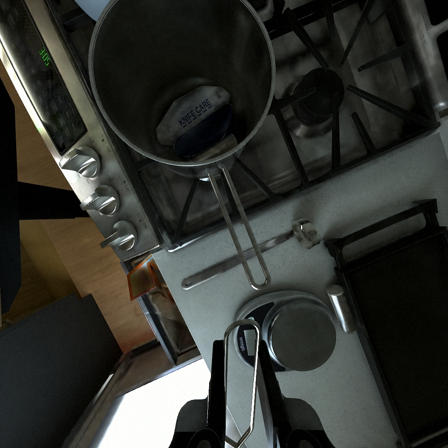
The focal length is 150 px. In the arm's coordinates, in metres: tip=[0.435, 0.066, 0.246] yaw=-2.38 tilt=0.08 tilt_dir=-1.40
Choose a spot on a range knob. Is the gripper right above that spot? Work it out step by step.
Range knob: pixel (104, 204)
Where the gripper would land: (223, 257)
Error right in the image ~ -0.208 m
Error up in the image ~ 0.103 m
Image right, in the arm's axes = (cos(yaw), sin(yaw)) = (cos(-2.38), sin(-2.38)) = (-0.724, -0.690)
Image up, in the arm's axes = (-sin(yaw), cos(yaw)) = (0.690, -0.724)
Move = error right * image right + error up * image up = -0.208 * (-0.724, -0.690) + 0.103 * (0.690, -0.724) = (0.222, 0.069) m
Target = tip + move = (0.435, 0.066) + (0.222, 0.069) = (0.657, 0.135) m
Distance to move = sqrt(0.222**2 + 0.069**2) = 0.232 m
Lined up (within 0.02 m)? 0.232 >= 0.02, so no
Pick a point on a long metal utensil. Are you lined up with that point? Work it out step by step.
Long metal utensil: pixel (310, 234)
Where the gripper would land: (223, 257)
Error right in the image ~ 0.141 m
Error up in the image ~ 0.054 m
Image right, in the arm's axes = (cos(yaw), sin(yaw)) = (cos(-2.38), sin(-2.38)) = (-0.724, -0.690)
Image up, in the arm's axes = (-sin(yaw), cos(yaw)) = (0.690, -0.724)
Move = error right * image right + error up * image up = 0.141 * (-0.724, -0.690) + 0.054 * (0.690, -0.724) = (-0.065, -0.136) m
Target = tip + move = (0.435, 0.066) + (-0.065, -0.136) = (0.370, -0.070) m
Distance to move = sqrt((-0.065)**2 + (-0.136)**2) = 0.151 m
Lined up (within 0.02 m)? 0.151 >= 0.02, so no
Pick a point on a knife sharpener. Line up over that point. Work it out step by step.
Knife sharpener: pixel (200, 110)
Where the gripper would land: (223, 257)
Error right in the image ~ -0.038 m
Error up in the image ~ 0.235 m
Image right, in the arm's axes = (cos(yaw), sin(yaw)) = (cos(-2.38), sin(-2.38)) = (-0.724, -0.690)
Image up, in the arm's axes = (-sin(yaw), cos(yaw)) = (0.690, -0.724)
Move = error right * image right + error up * image up = -0.038 * (-0.724, -0.690) + 0.235 * (0.690, -0.724) = (0.190, -0.144) m
Target = tip + move = (0.435, 0.066) + (0.190, -0.144) = (0.625, -0.078) m
Distance to move = sqrt(0.190**2 + (-0.144)**2) = 0.238 m
Already lined up (within 0.02 m)? 0.238 >= 0.02, so no
